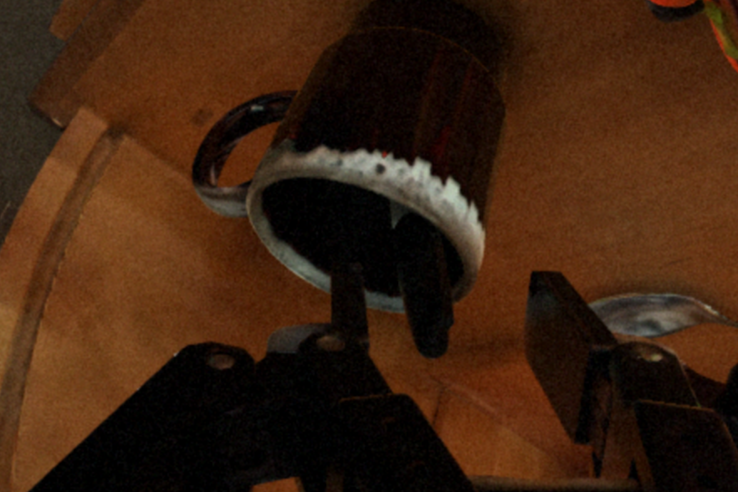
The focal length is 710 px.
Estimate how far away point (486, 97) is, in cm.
21.9
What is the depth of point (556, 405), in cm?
14.7
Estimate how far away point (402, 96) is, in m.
0.204
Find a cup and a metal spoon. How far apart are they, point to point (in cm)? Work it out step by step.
Cup: at (379, 139), depth ≈ 19.4 cm
Metal spoon: at (628, 310), depth ≈ 34.8 cm
Gap in the image plane ≈ 15.0 cm
Depth gap = 34.8 - 19.4 = 15.4 cm
Distance = √(gap in the image plane² + depth gap²) = √(15.0² + 15.4²) = 21.5 cm
